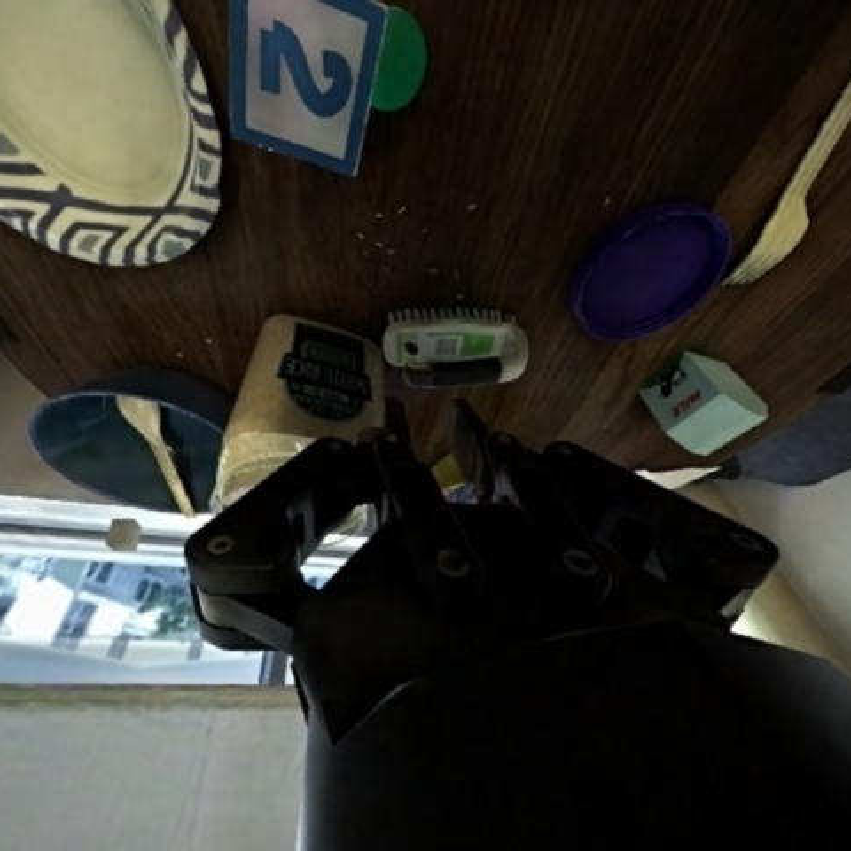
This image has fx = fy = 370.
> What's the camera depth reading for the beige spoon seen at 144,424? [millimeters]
339 mm
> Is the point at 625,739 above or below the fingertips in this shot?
below
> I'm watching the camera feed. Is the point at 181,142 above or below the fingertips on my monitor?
above
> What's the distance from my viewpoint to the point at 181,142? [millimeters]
202 mm
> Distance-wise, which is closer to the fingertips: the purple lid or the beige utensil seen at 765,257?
the purple lid
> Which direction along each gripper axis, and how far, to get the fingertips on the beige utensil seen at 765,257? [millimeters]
right by 242 mm, up by 64 mm, forward by 103 mm
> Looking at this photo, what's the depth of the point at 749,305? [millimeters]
290 mm
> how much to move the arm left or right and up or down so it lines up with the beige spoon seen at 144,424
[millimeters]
left by 224 mm, down by 75 mm
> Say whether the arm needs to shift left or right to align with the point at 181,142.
left
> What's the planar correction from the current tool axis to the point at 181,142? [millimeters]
left by 122 mm, up by 122 mm
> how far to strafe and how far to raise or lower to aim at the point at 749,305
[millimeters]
right by 275 mm, up by 29 mm
